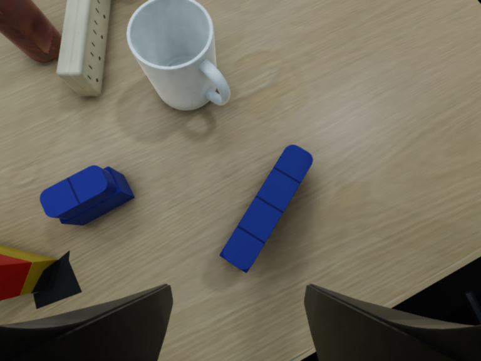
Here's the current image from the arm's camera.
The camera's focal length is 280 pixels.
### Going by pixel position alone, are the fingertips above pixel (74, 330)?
yes

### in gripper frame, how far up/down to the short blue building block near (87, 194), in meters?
down by 0.033 m

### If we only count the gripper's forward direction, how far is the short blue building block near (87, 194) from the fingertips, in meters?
roughly 0.133 m

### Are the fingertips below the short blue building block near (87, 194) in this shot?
yes

